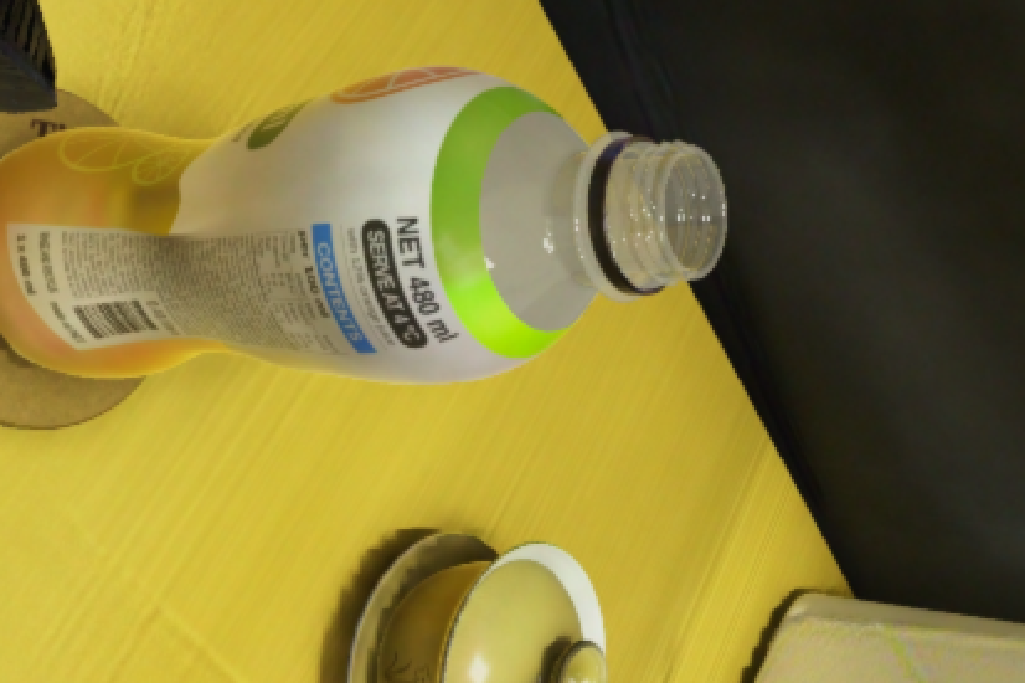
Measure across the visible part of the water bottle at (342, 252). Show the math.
True size ≈ 6.0 cm
Endpoints: (342, 87), (342, 376)
Size in the image = 376 - 87 = 289 px
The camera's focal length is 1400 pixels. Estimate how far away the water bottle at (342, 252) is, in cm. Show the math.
Depth = focal length * true size / size in the image = 1400 * 6.0 / 289 = 29.1 cm
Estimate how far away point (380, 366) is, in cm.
29.2
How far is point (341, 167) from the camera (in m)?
0.27
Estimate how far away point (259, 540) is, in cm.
46.1
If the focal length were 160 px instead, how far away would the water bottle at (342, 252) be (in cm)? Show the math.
Depth = focal length * true size / size in the image = 160 * 6.0 / 289 = 3.3 cm
